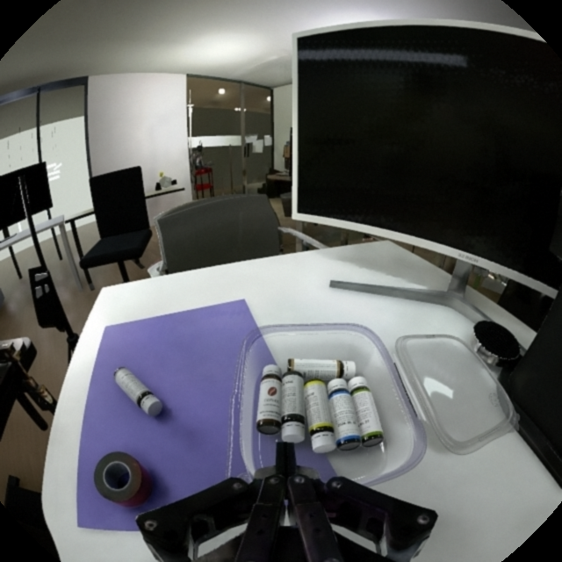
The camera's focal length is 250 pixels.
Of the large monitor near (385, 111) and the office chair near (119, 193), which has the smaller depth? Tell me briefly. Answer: The large monitor is nearer the lens.
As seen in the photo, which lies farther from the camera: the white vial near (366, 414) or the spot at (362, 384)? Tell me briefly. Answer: The spot at (362, 384), it's more distant.
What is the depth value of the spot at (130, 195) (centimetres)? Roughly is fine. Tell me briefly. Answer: 147cm.
